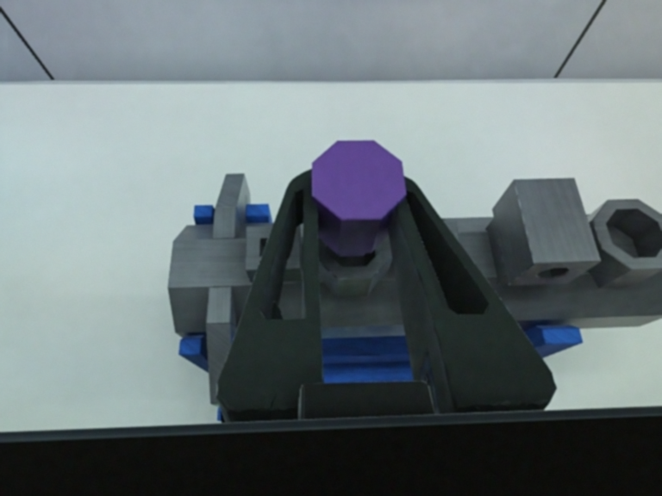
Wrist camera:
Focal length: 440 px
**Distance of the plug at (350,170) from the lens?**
109 mm

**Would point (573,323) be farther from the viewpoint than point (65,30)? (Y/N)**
N

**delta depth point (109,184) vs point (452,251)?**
209 mm

